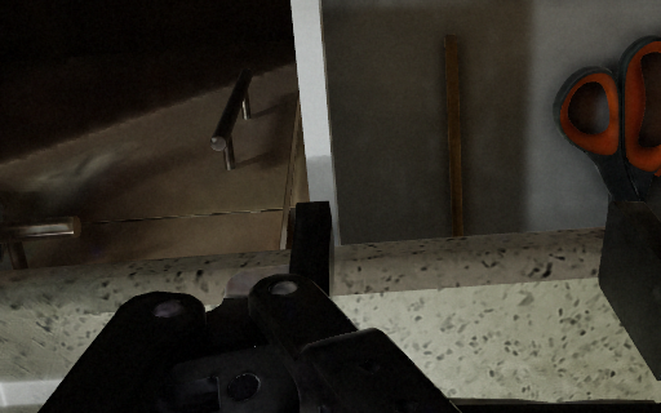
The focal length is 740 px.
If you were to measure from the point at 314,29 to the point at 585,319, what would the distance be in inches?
6.90

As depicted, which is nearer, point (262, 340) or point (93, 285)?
point (262, 340)

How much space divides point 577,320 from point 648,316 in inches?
7.63

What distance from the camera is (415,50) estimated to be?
41.0 centimetres

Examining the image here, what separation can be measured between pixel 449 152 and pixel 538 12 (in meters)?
0.090

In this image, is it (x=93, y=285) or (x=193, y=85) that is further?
(x=193, y=85)

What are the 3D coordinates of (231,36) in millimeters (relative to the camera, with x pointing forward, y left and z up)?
(1130, 150, 258)

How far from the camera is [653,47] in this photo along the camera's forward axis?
394 millimetres

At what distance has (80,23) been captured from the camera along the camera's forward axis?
1.121 m

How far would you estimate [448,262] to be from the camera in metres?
0.322

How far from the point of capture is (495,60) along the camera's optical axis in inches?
16.24

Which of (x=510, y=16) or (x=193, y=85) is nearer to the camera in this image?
(x=510, y=16)

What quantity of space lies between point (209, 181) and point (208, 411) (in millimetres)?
433

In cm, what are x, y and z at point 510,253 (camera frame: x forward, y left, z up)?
(32.3, -7.8, -2.0)

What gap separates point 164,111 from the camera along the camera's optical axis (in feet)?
2.400

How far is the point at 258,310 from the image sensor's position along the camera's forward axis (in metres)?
0.118

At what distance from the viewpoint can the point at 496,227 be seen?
453mm
